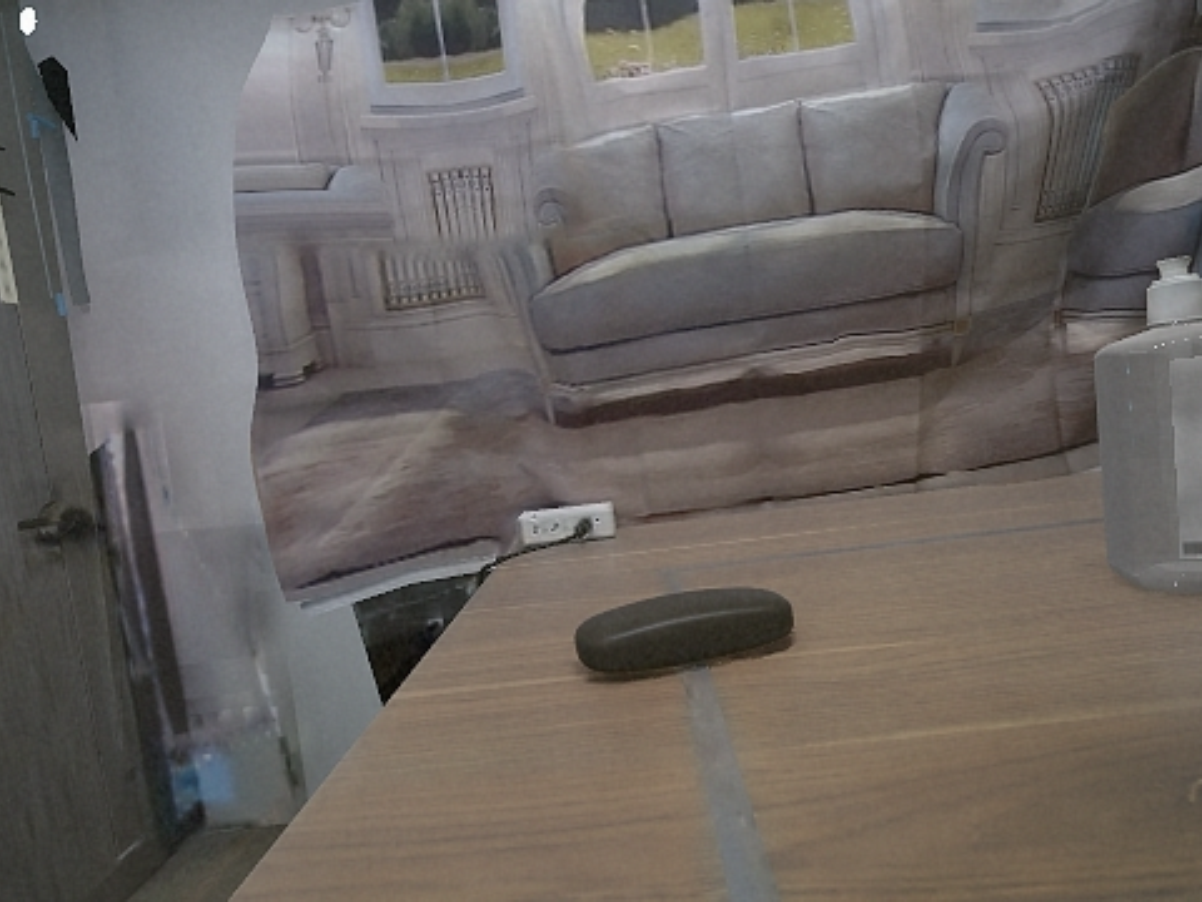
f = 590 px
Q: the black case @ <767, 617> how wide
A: Just about 2.2 inches.
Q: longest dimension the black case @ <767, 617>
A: About 6.2 inches.
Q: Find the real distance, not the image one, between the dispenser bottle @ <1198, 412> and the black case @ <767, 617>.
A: ~13.1 inches
